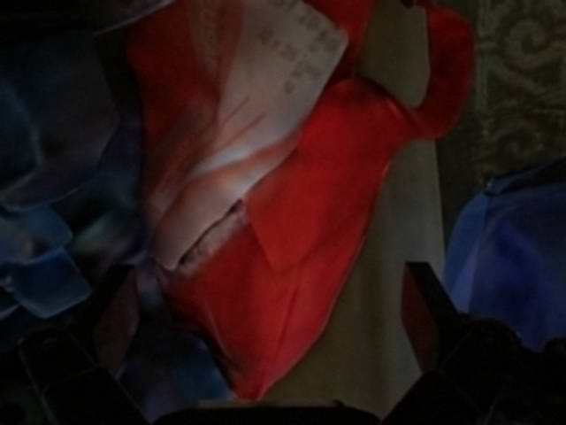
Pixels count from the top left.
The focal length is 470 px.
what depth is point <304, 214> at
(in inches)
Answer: 11 in from the camera.
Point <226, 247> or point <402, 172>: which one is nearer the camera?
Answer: The nearer one is point <226, 247>.
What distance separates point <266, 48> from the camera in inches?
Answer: The depth is 9 in.
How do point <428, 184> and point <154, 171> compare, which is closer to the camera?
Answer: That would be point <154, 171>.
